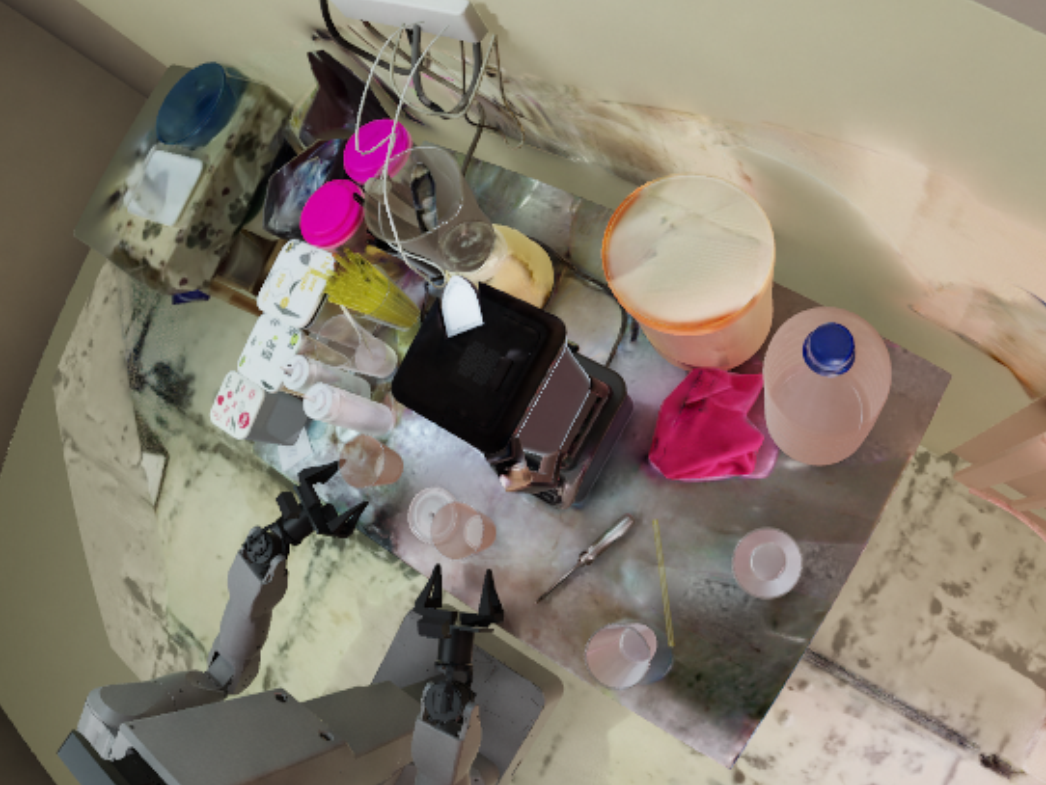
Input: For the big water bottle near x=832, y=425 and the pink cloth near x=705, y=406, whose distance to the camera is larger?
Output: the pink cloth
Input: Planning a pinch grasp on the pink cloth near x=705, y=406: how wide is it (cm)?
Output: 15.5 cm
